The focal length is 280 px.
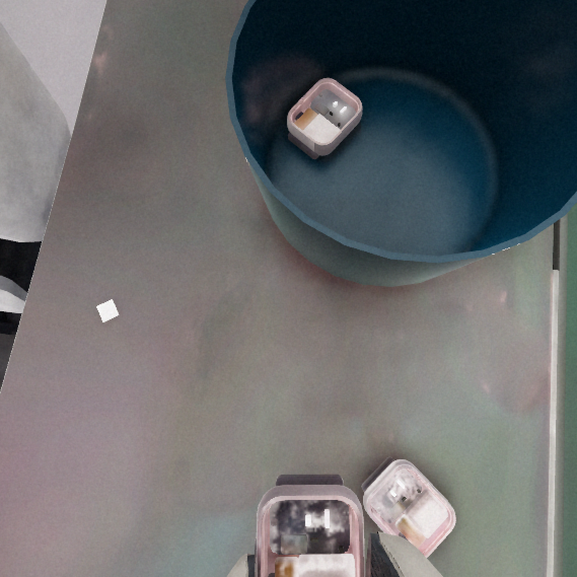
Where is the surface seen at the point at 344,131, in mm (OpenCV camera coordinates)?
(39, -101, 198)

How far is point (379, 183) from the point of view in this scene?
20.0 cm

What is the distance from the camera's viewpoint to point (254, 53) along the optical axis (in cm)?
16.3

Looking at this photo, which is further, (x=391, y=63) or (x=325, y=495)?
(x=391, y=63)

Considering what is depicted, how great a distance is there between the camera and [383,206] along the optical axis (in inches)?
7.68

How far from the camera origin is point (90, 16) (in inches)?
53.74

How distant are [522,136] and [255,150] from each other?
163 millimetres

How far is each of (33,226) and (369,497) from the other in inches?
13.40

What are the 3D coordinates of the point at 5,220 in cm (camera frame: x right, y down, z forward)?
(-21.8, -4.9, 24.4)

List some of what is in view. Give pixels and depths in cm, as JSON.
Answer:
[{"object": "pink case", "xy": [293, 520], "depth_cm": 9.1}]

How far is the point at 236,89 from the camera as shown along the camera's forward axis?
0.148 metres

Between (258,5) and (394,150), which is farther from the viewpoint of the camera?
(394,150)

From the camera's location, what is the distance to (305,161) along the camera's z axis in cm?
20.7

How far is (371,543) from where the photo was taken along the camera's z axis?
0.068 meters

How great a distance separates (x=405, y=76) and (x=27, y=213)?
31.6 cm

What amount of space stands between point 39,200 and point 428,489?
369 millimetres

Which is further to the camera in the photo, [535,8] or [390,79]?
[390,79]

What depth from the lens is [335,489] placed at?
0.301ft
